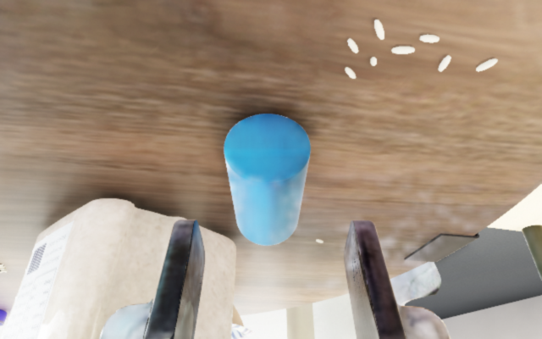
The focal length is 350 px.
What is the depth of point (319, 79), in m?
0.117
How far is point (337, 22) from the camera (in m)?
0.099
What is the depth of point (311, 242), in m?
0.246
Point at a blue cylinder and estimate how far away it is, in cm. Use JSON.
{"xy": [279, 180], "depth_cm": 11.5}
